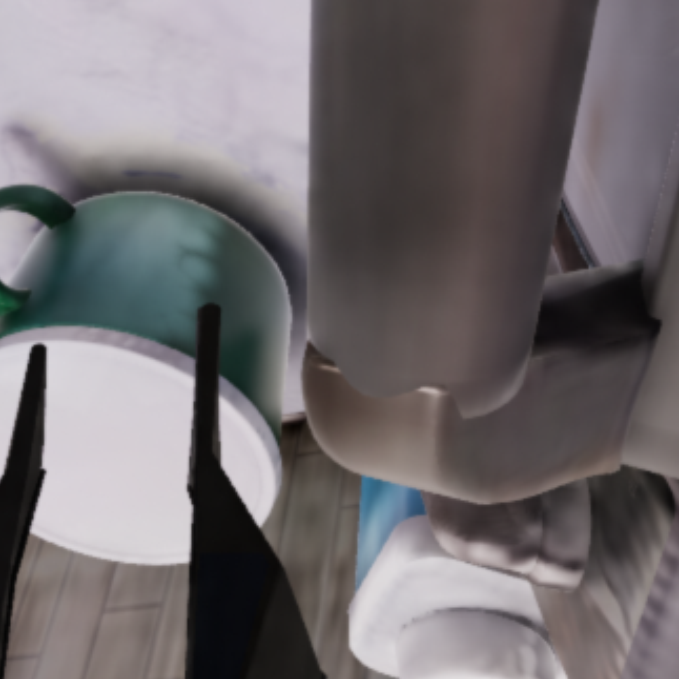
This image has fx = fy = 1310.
Q: I'd like the distance from the camera to the surface at (x=118, y=259). In cm, please.
A: 40.9 centimeters.
Q: How much distance separates the camera from the surface at (x=190, y=162) in cm?
A: Estimated at 43.7 centimeters.
Q: Quick one: depth of the surface at (x=585, y=373) in cm?
A: It's 17.9 centimeters away.
Q: How much farther from the camera is the surface at (x=305, y=34) than the surface at (x=431, y=469) in cm?
A: That's about 21.7 centimeters.
Q: What's the depth of the surface at (x=59, y=419) in this frame in cm?
A: The depth is 40.9 centimeters.
Q: Tell me how far into the scene the surface at (x=165, y=207) sits, measured from the camera. In cm, please.
A: The surface at (x=165, y=207) sits about 43.2 centimeters away.
